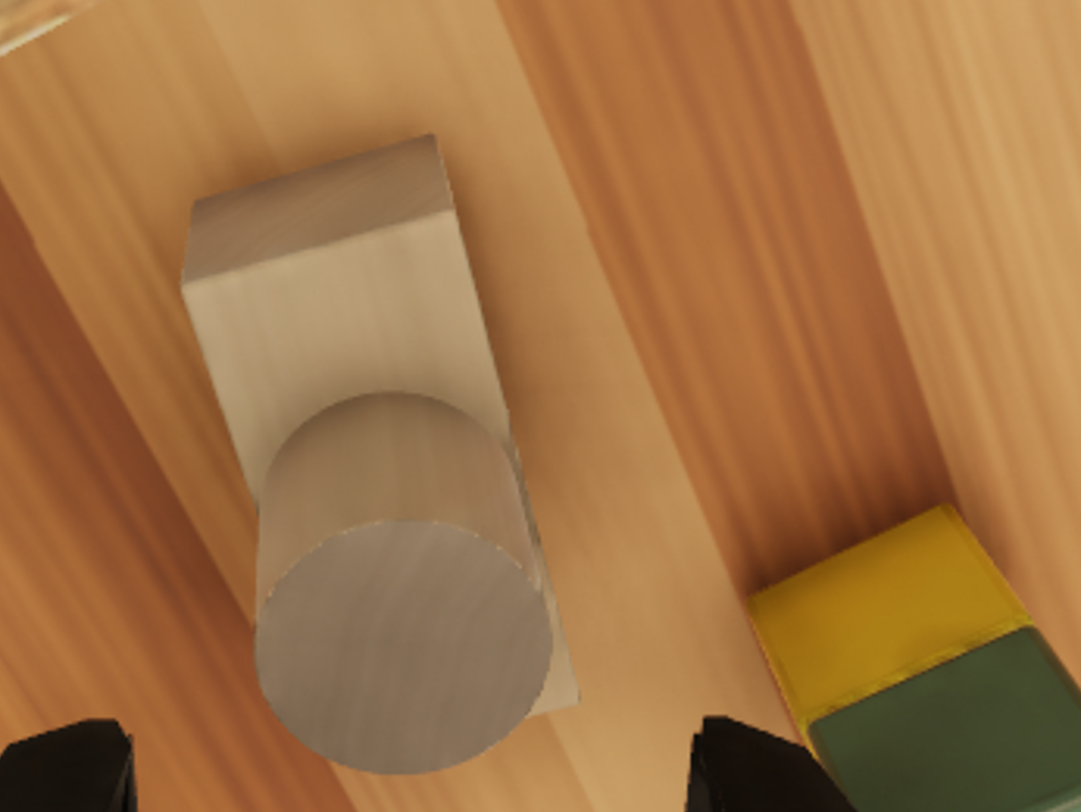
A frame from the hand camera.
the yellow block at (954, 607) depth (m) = 0.211
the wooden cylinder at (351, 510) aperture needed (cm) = 2.7
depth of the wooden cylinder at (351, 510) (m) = 0.166
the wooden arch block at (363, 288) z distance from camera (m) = 0.184
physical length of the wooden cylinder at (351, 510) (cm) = 3.9
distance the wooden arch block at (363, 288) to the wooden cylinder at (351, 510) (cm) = 2.9
